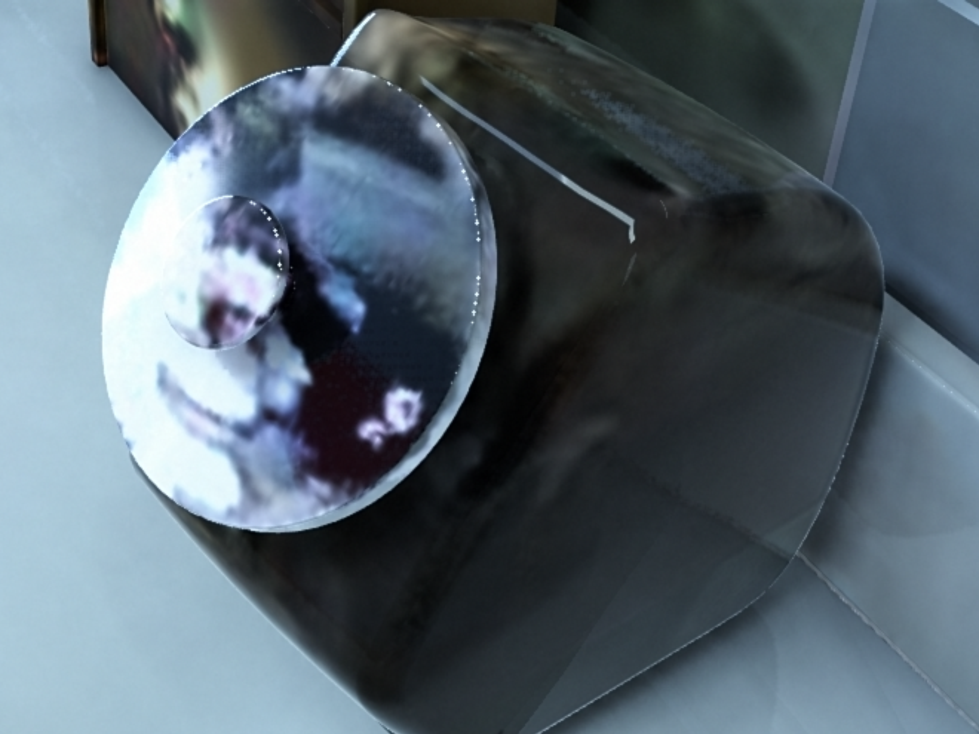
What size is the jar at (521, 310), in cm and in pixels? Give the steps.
Physical size ≈ 19.1 cm
Endpoints: (253, 606), (706, 107)
Apparent size = √((706 − 253)² + (606 − 107)²) = 674 px
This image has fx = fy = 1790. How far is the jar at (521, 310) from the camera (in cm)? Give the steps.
Depth = focal length × physical size / apparent size = 1790 × 19.1 / 674 = 50.7 cm
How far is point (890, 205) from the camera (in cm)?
56.4
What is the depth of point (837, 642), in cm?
59.8
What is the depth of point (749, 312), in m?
0.486
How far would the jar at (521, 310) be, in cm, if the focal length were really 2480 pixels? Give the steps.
Depth = focal length × physical size / apparent size = 2480 × 19.1 / 674 = 70.3 cm
